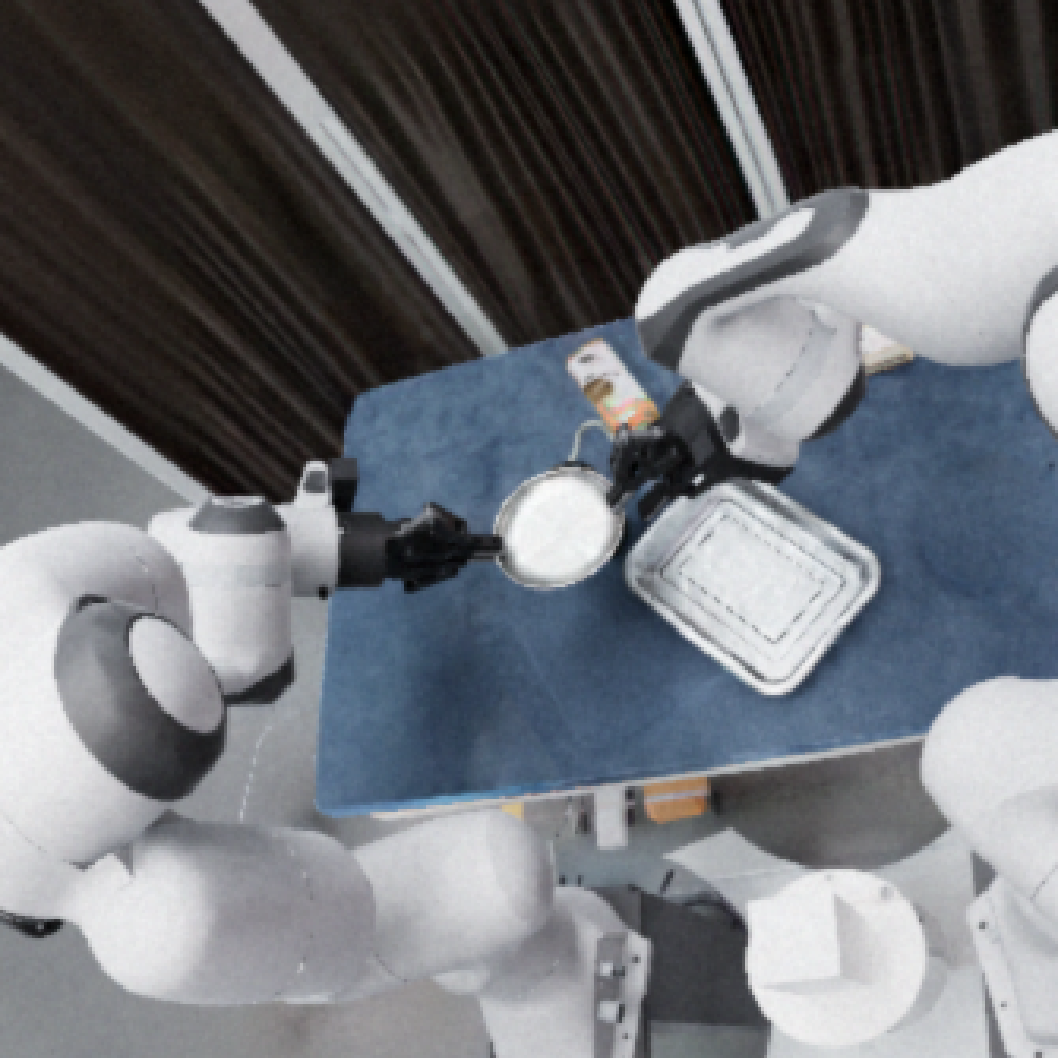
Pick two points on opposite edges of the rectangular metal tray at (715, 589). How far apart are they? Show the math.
Real span: about 19.0 cm
Edge pixels: (693, 643), (805, 508)
Span in pixels = sqrt((805 - 693)^2 + (643 - 508)^2) = 175 px
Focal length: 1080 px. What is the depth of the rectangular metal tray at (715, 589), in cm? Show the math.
Distance = focal length * real span / span in pixels = 1080 * 19.0 / 175 = 117.3 cm
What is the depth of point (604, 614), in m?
1.209
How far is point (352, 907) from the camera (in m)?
0.629
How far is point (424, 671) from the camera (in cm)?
126.9
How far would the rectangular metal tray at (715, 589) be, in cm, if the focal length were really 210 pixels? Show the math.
Distance = focal length * real span / span in pixels = 210 * 19.0 / 175 = 22.8 cm
